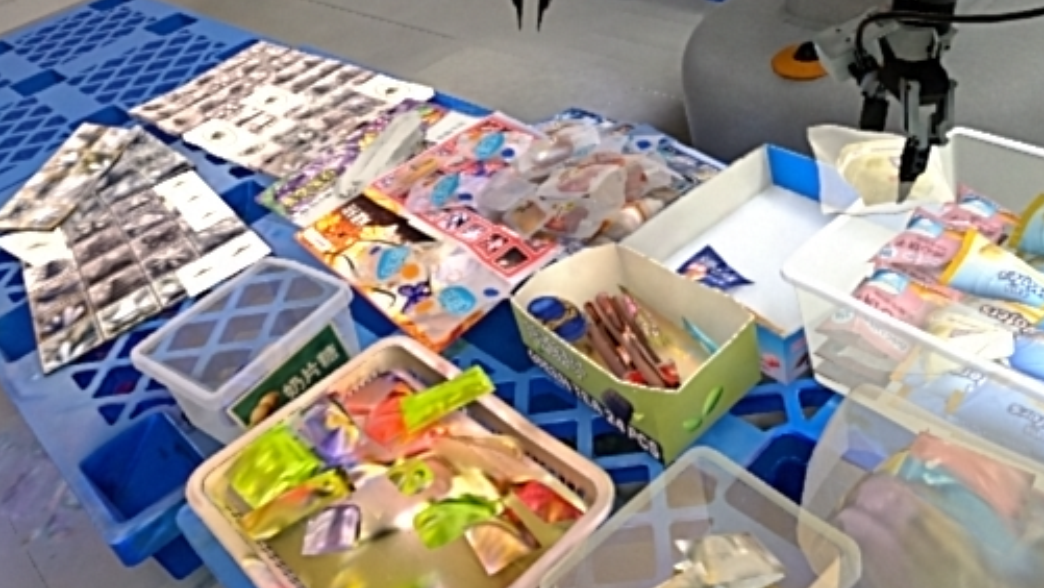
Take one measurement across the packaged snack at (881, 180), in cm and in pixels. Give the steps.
True size: about 7.3 cm
Edges: (881, 133), (881, 212)
Size in pixels = 212 - 133 = 79 px
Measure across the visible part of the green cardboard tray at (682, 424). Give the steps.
True size: about 25.3 cm
Edges: (551, 265), (731, 408)
Size in pixels = sqrt((731 - 551)^2 + (408 - 265)^2) = 230 px
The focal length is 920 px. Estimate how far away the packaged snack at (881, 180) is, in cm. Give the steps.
Depth = focal length * true size / size in pixels = 920 * 7.3 / 79 = 85.0 cm
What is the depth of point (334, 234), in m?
1.268
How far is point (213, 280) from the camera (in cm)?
127.3
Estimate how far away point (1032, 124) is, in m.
1.109
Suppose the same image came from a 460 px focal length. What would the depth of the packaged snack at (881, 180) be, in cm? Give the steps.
Depth = focal length * true size / size in pixels = 460 * 7.3 / 79 = 42.5 cm
